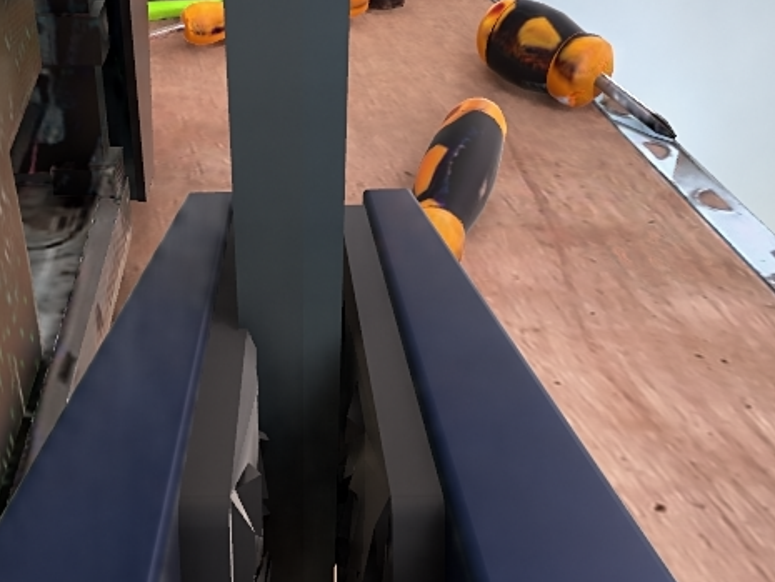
(1) left or right of the gripper, the slim orange black screwdriver located at (199, 30)?
Solution: left
(2) Can you confirm the screwdriver located at (505, 34) lies to the right of the end effector? True or false?
Solution: true
(3) Distance the end effector must still advance to draw level with the screwdriver located at (505, 34), in millimeters? Digits only.
Solution: 395
(4) Camera distance of the slim orange black screwdriver located at (199, 30), in millimeters? Digits only.
Solution: 496
